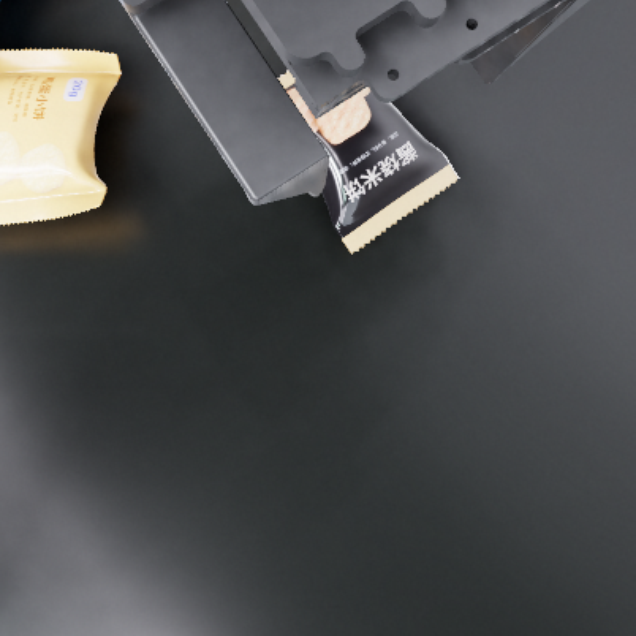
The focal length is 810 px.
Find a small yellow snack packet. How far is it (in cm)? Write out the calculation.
Position in the image: (38, 133)
Endpoints: (29, 221), (45, 49)
Apparent size = √((45 − 29)² + (221 − 49)²) = 173 px
True size ≈ 7.4 cm
Depth = focal length × true size ÷ apparent size = 810 × 7.4 ÷ 173 = 34.6 cm
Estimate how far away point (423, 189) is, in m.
0.329
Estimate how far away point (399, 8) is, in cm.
17.0
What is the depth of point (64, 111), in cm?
32.0
